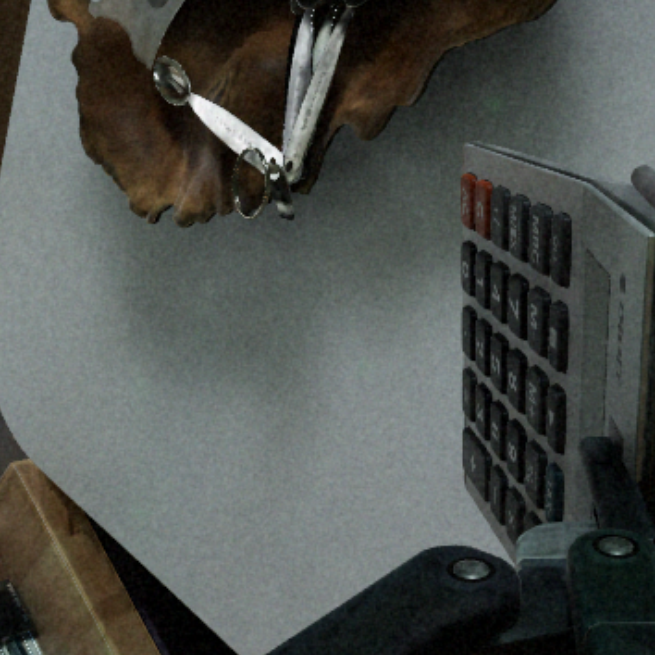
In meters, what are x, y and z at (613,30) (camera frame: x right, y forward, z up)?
(0.111, 0.373, 0.114)

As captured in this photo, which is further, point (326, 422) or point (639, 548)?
point (326, 422)

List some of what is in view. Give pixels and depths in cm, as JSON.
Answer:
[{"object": "calculator", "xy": [556, 269], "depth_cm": 19.1}]

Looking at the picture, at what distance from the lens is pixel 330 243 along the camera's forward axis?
0.476 metres

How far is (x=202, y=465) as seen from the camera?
1.808ft

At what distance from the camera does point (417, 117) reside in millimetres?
436

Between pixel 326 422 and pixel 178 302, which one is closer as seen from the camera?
pixel 326 422

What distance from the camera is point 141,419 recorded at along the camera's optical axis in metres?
0.583

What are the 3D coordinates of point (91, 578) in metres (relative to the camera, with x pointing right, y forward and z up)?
(-0.149, 0.629, -0.161)

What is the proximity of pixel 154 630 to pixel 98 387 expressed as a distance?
0.545 ft

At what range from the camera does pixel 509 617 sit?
0.109 m

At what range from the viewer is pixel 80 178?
1.968 feet

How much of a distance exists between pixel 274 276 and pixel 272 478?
0.349ft

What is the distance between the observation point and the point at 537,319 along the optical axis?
8.06 inches

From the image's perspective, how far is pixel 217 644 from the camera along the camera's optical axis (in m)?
0.658

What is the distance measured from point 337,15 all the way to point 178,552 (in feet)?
1.026

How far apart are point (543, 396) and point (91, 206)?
17.28 inches
